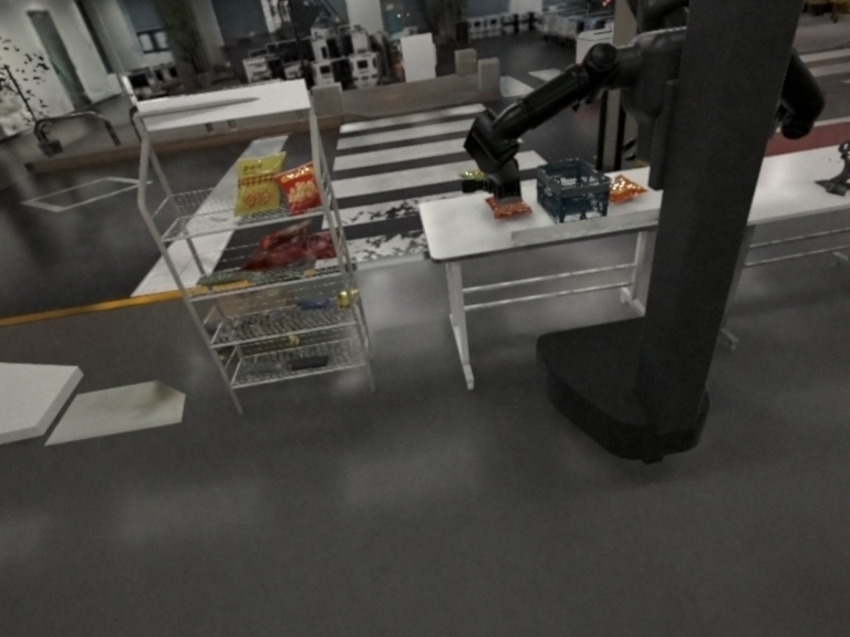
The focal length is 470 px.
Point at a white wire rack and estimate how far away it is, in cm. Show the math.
Location: (232, 108)
Endpoints: (169, 268), (343, 225)
Apparent size = √((343 - 169)² + (268 - 225)²) = 179 px
Actual size ≈ 72.9 cm
Depth = focal length · actual size / apparent size = 470 · 72.9 / 179 = 191.4 cm
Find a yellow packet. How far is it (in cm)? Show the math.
Location: (250, 178)
Endpoints: (258, 212), (261, 157)
Apparent size = √((261 - 258)² + (212 - 157)²) = 55 px
Actual size ≈ 22.4 cm
Depth = focal length · actual size / apparent size = 470 · 22.4 / 55 = 191.4 cm
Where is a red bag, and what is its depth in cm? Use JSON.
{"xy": [279, 248], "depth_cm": 206.0}
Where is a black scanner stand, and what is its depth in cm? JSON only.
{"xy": [833, 183], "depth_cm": 193.6}
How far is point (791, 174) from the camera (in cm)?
212.8
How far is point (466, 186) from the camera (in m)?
1.60
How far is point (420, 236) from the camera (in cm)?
374.0
